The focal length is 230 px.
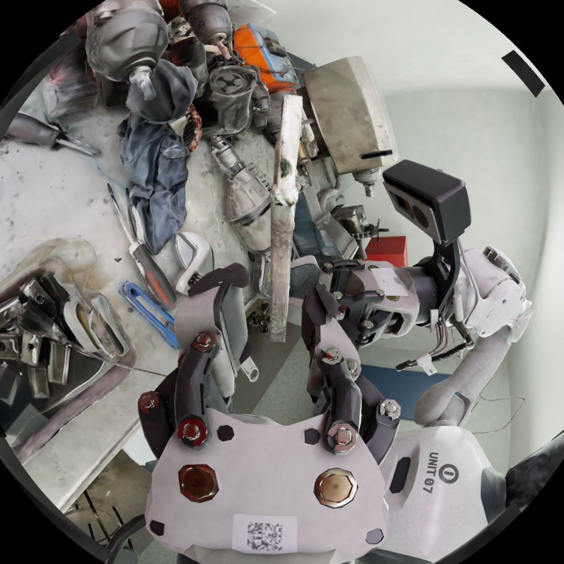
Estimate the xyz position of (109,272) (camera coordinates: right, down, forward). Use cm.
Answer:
(-22.9, -1.2, 24.4)

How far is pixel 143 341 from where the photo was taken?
28.5cm

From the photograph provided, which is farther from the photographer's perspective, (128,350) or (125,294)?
(125,294)

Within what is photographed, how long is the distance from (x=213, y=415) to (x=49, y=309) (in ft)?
0.845

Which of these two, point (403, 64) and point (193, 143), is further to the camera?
point (403, 64)

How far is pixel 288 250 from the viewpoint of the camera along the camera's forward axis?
132mm

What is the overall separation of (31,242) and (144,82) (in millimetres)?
224

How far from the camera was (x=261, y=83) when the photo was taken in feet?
1.088

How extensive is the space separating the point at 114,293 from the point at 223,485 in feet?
0.973

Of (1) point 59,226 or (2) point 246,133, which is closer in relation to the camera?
(1) point 59,226

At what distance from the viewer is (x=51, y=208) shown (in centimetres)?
16.8

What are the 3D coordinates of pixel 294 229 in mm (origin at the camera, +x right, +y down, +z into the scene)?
(29, -122, 521)

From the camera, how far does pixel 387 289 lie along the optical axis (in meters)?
0.178

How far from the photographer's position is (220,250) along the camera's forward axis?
40.6cm

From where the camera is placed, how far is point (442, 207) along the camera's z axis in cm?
9.7

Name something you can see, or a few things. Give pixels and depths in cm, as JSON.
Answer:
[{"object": "dark blue rag", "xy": [148, 133], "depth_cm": 19.5}]

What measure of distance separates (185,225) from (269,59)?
42.7 cm

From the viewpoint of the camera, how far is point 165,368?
1.025ft
